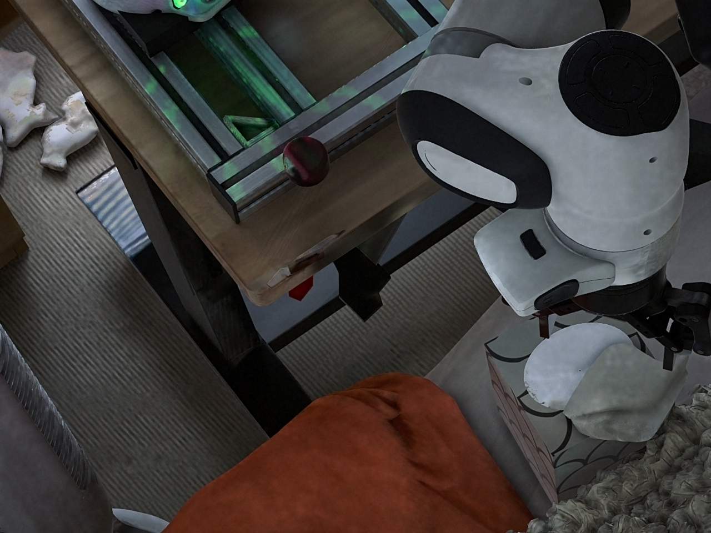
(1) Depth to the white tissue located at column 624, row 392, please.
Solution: 1.4 metres
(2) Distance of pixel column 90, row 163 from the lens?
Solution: 2.6 metres
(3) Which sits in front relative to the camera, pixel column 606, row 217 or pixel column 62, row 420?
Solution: Pixel column 606, row 217
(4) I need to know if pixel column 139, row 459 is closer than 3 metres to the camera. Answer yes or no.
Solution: Yes
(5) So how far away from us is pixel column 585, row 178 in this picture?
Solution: 1.1 metres
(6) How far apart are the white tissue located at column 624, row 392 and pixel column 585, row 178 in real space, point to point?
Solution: 0.4 metres
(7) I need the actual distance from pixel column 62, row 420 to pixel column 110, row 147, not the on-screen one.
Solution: 0.3 metres
